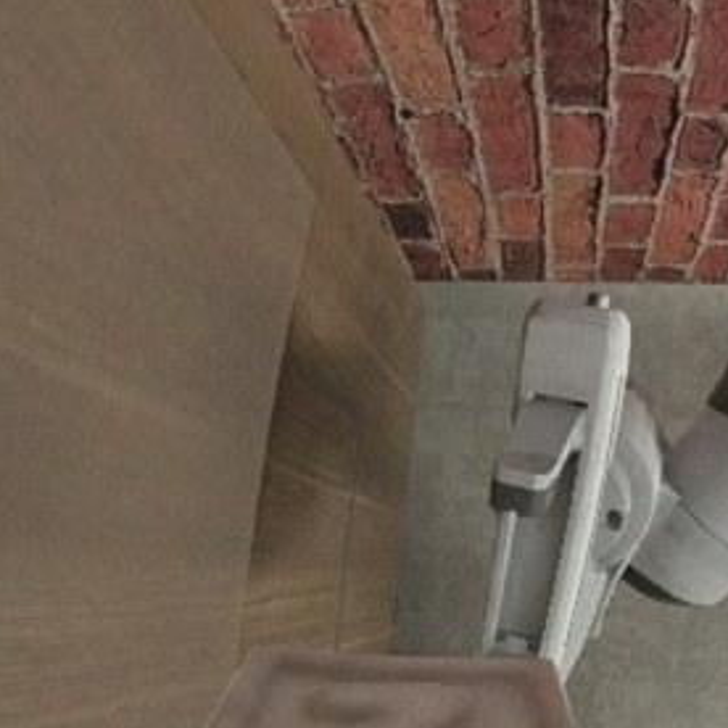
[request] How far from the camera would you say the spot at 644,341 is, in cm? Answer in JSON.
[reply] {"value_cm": 82.6}
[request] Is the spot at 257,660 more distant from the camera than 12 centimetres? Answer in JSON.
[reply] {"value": false}
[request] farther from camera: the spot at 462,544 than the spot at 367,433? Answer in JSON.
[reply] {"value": true}
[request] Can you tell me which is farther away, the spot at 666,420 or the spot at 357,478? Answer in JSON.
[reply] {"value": "spot at 666,420"}
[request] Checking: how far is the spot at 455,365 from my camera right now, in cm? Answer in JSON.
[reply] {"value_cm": 91.4}
